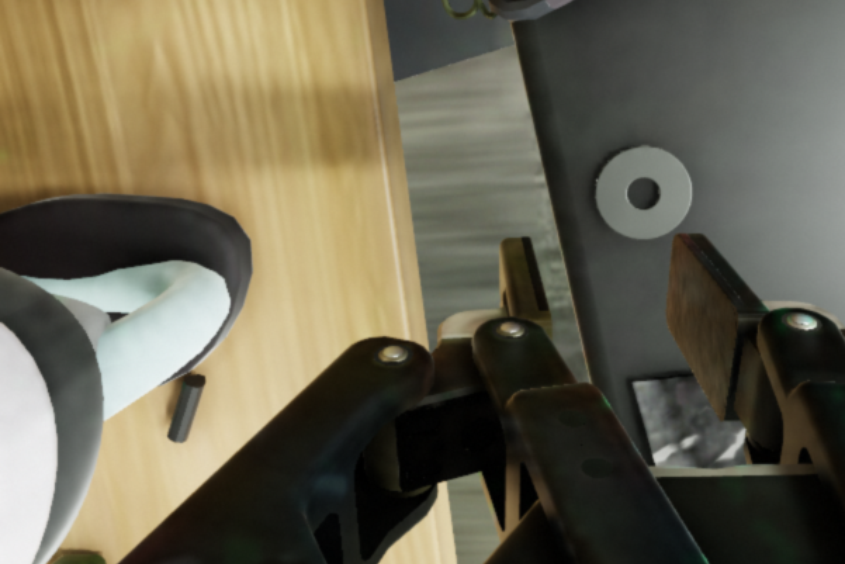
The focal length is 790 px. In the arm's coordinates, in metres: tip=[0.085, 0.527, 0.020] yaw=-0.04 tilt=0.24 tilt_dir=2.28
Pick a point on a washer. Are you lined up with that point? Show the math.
Washer: at (613, 187)
Spot straight below the gripper: (595, 229)
Error right in the picture ≈ 0.005 m
Error up in the picture ≈ 0.012 m
Picture right, in the arm's axes = (cos(yaw), sin(yaw)) = (cos(-0.04), sin(-0.04)) = (0.999, -0.040)
Picture up, in the arm's axes = (-sin(yaw), cos(yaw)) = (0.040, 0.999)
Move = error right × picture right + error up × picture up = 0.005 × (0.999, -0.040) + 0.012 × (0.040, 0.999) = (0.005, 0.012) m
Target = tip + move = (0.085, 0.527) + (0.005, 0.012) = (0.090, 0.539) m
Length of the move = √(0.005² + 0.012²) = 0.013 m
Lined up (within 0.02 m)? 0.013 < 0.02, so yes
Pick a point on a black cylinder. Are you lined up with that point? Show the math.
Black cylinder: at (182, 435)
Spot straight below the gripper: (595, 229)
Error right in the picture ≈ -0.171 m
Error up in the picture ≈ -0.108 m
Picture right, in the arm's axes = (cos(yaw), sin(yaw)) = (cos(-0.04), sin(-0.04)) = (0.999, -0.040)
Picture up, in the arm's axes = (-sin(yaw), cos(yaw)) = (0.040, 0.999)
Move = error right × picture right + error up × picture up = -0.171 × (0.999, -0.040) + (-0.108) × (0.040, 0.999) = (-0.175, -0.101) m
Target = tip + move = (0.085, 0.527) + (-0.175, -0.101) = (-0.090, 0.426) m
Length of the move = √((-0.175)² + (-0.101)²) = 0.202 m
Lined up (within 0.02 m)? 0.202 ≥ 0.02, so no
